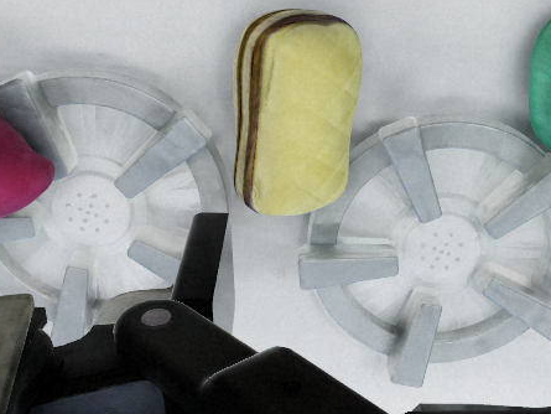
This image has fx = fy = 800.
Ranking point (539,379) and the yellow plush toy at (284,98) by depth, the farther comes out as point (539,379).
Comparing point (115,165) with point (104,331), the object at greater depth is point (115,165).
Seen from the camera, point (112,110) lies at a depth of 37.2 cm.
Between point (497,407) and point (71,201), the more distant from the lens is point (71,201).
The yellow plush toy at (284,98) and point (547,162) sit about 13.1 cm from each other.
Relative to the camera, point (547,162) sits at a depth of 36.3 cm.
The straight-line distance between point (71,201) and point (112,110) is 4.7 cm.
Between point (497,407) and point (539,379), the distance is 35.8 cm.
